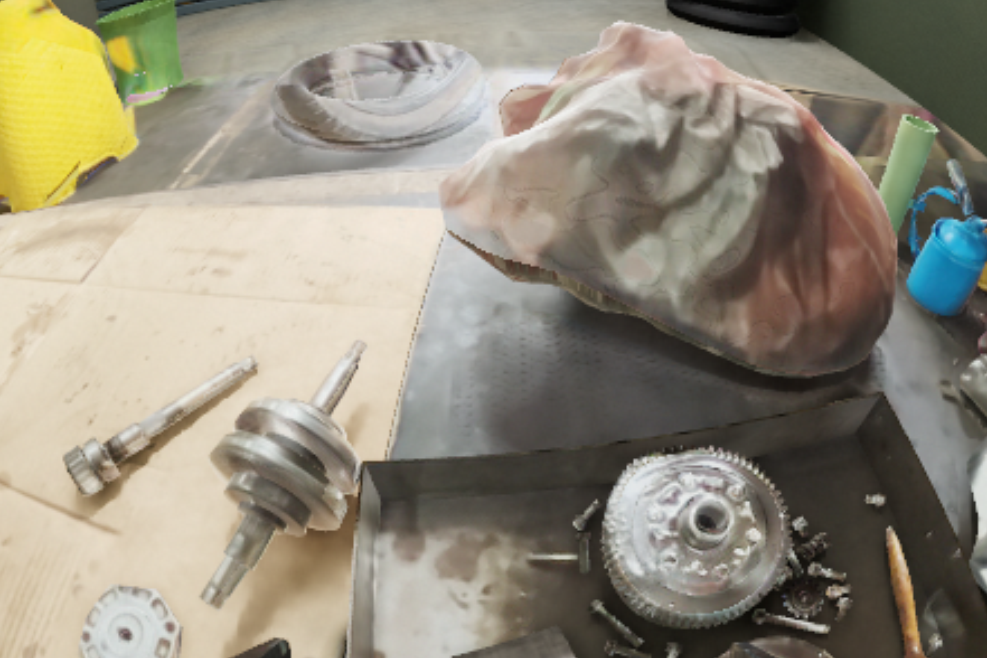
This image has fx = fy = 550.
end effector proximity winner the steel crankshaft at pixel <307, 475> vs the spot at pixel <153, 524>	the steel crankshaft
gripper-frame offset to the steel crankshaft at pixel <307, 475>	11 cm to the left, 1 cm down, 16 cm forward
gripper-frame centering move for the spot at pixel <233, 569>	16 cm to the left, 7 cm down
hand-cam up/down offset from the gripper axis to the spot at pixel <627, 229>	13 cm up
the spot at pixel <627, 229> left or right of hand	right
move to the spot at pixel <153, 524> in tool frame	26 cm to the left, 8 cm down, 20 cm forward
